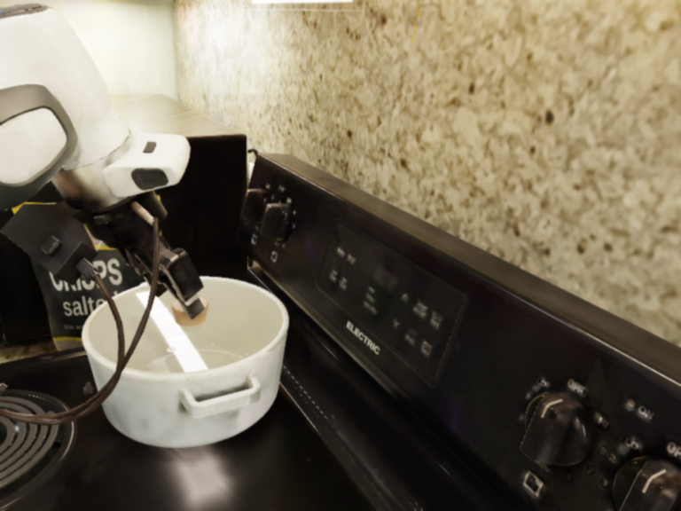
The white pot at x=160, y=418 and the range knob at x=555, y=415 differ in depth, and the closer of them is the range knob.
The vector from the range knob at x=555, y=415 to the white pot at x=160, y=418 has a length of forty-two centimetres.
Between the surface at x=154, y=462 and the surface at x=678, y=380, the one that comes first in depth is the surface at x=678, y=380.
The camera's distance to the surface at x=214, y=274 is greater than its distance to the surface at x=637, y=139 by sixty-four centimetres.
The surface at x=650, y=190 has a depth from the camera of forty-two centimetres.
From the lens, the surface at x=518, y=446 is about forty-two centimetres away.
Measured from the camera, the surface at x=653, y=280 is forty-three centimetres away.
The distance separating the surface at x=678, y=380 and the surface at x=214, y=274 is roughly eighty-six centimetres.
